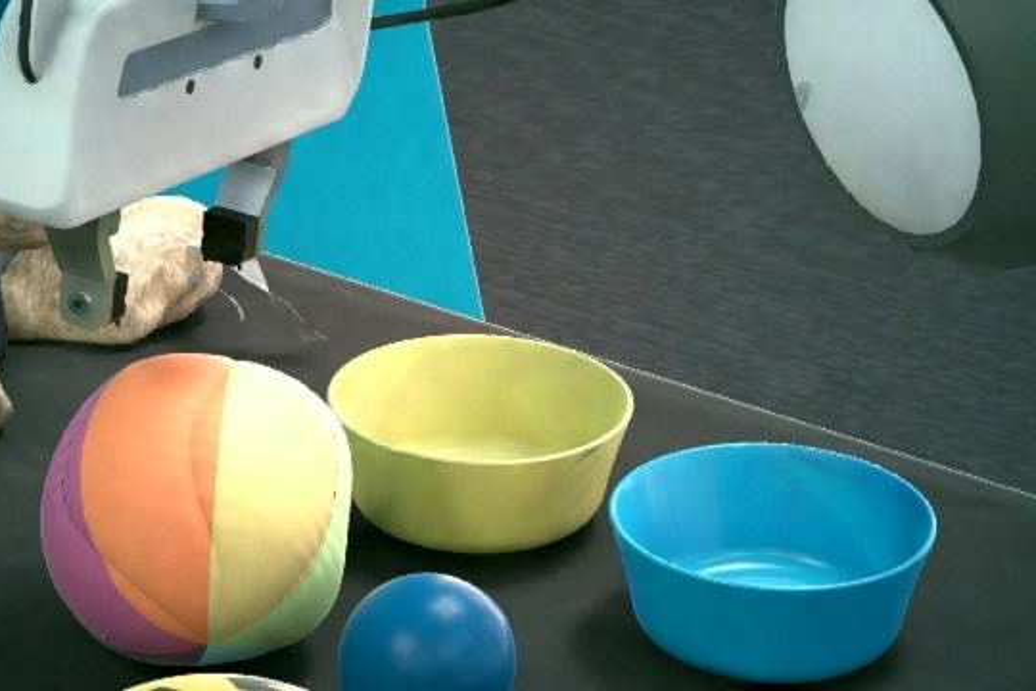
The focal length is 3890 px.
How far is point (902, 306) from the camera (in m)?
3.130
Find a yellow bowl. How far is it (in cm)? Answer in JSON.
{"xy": [518, 409], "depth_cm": 153.7}
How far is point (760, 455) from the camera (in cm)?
145.1
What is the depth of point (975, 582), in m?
1.457
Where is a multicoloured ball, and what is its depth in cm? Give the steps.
Location: (154, 484)
Opposite edges: (195, 353), (195, 666)
Span in the image = 666 − 353 = 313 px
Actual span ≈ 10.9 cm
Depth = focal length × actual span ÷ span in the image = 3890 × 10.9 ÷ 313 = 135.5 cm
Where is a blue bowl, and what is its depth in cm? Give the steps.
Location: (795, 590)
Opposite edges: (623, 563), (924, 563)
Span in the image = 924 − 623 = 301 px
Actual span ≈ 10.6 cm
Depth = focal length × actual span ÷ span in the image = 3890 × 10.6 ÷ 301 = 137.0 cm
